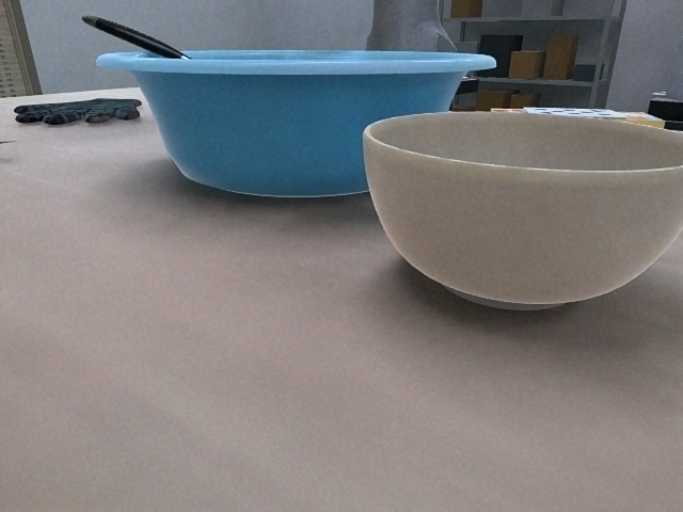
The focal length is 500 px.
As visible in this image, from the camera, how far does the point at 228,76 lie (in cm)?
25.1

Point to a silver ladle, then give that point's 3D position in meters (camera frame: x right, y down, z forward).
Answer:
(115,31), at (-0.166, -0.165, 0.371)

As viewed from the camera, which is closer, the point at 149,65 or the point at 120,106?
the point at 149,65

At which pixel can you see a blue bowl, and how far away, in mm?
(201, 120), 280 mm

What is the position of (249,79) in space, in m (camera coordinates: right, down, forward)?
(-0.046, -0.088, 0.251)

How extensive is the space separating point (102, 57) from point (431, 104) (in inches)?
7.48

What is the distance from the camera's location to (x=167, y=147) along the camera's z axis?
0.327 meters

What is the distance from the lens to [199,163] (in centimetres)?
30.2

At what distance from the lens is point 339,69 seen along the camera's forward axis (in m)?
0.234

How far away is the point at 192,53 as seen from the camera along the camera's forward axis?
16.38 inches

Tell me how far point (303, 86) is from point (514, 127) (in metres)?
0.105

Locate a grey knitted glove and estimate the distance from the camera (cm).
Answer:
(93,110), 59.7 cm

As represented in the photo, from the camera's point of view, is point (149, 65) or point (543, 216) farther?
point (149, 65)

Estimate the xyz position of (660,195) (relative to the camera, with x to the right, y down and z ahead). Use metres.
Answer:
(0.086, -0.016, 0.136)

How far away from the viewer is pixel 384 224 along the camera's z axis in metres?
0.183

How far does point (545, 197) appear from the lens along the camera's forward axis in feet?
0.439

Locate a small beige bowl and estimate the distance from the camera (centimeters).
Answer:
(585, 207), 13.4 centimeters

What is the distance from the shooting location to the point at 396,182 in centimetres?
15.9

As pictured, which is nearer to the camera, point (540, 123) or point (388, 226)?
point (388, 226)

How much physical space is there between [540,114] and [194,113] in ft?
0.589

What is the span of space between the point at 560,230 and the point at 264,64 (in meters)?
0.157
